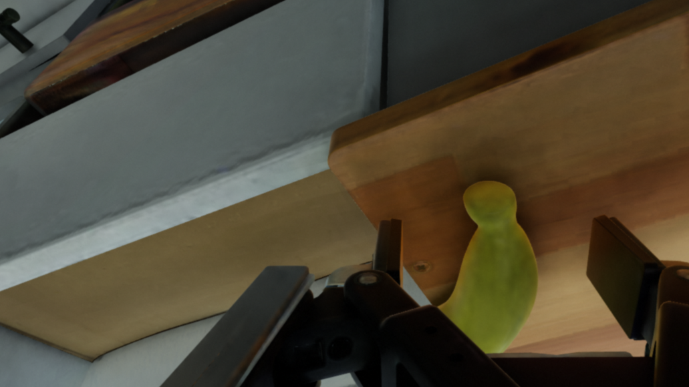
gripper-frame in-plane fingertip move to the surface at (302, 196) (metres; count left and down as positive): 0.088, 0.030
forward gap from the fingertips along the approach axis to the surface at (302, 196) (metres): 0.120
